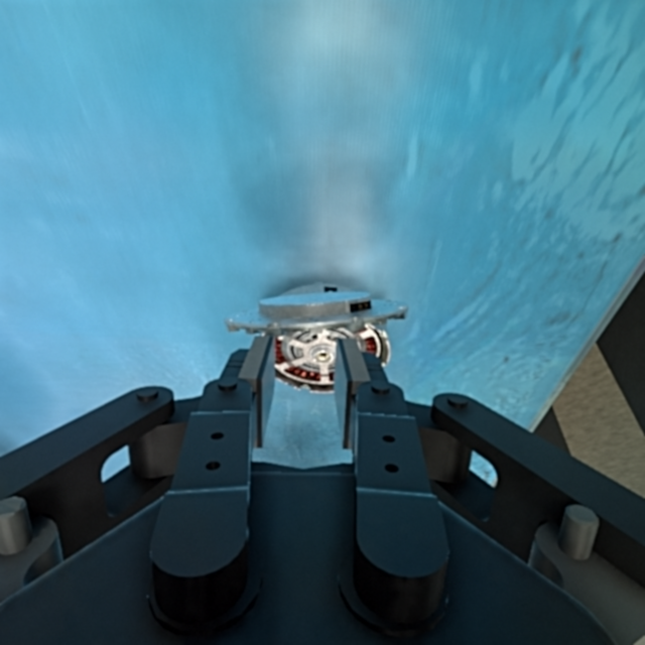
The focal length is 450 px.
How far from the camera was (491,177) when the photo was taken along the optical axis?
25.7cm

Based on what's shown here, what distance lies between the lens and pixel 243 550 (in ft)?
0.186

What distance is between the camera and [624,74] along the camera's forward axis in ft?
0.709

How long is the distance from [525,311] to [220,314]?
0.766 ft

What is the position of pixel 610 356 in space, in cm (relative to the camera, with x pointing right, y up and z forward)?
(31.4, -3.7, 48.6)

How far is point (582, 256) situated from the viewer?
0.299 metres

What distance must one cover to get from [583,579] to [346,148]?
22.3 cm

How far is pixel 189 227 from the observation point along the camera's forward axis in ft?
0.933

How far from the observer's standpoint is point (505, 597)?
61mm

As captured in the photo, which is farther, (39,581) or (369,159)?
(369,159)

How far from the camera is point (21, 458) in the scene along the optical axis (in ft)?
0.273

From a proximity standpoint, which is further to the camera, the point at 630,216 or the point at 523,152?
the point at 630,216

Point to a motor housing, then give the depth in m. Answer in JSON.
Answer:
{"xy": [304, 318], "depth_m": 0.204}

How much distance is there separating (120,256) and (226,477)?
0.883 ft

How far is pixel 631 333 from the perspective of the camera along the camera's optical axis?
45.4 cm

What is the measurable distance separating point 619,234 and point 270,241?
0.224 m

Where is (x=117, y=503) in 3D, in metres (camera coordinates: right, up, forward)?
(-0.046, -0.041, 0.100)

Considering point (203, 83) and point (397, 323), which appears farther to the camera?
point (397, 323)
